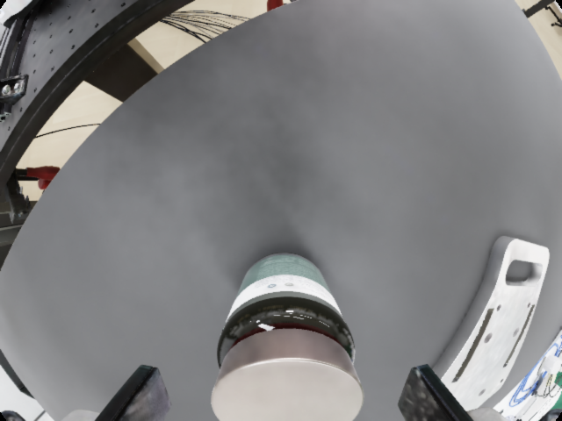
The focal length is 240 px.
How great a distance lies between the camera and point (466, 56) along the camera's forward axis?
0.531 ft

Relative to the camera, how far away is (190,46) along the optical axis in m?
0.85

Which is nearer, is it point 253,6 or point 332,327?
point 332,327

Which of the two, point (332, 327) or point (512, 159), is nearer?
point (332, 327)

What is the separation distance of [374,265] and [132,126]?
23.3cm

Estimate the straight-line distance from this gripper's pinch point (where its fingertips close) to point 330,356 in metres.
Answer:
0.02

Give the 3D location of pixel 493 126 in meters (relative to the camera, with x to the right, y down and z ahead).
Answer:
(0.221, -0.088, 0.168)

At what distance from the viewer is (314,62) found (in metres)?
0.17

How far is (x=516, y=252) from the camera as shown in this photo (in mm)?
157

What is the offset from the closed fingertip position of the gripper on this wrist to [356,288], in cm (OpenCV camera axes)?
(6.0, 0.0, 10.5)

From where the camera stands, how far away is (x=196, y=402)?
190mm

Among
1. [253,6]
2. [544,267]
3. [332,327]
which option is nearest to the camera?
[332,327]

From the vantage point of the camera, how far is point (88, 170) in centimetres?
17.0

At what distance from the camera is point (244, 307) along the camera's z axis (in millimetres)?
96

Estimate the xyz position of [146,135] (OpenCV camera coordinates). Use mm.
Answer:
(-111, -62, 169)

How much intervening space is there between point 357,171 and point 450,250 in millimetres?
118

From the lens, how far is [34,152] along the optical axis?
2.880ft

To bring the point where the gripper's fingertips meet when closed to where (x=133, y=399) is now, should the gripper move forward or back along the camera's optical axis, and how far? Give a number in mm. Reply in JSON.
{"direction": "back", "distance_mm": 31}

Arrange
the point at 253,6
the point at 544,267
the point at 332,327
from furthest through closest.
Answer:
the point at 253,6 → the point at 544,267 → the point at 332,327

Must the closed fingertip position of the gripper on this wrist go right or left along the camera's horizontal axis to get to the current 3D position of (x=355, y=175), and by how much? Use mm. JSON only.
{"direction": "right", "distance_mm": 55}

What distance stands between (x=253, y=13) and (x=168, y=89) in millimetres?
1060

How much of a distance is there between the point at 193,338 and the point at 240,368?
0.505ft

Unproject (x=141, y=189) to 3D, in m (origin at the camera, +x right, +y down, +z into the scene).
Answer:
(-0.114, -0.017, 0.172)

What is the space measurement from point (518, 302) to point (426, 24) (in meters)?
0.32

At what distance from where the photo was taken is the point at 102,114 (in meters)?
0.87

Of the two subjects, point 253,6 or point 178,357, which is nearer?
point 178,357

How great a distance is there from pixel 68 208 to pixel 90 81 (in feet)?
0.58
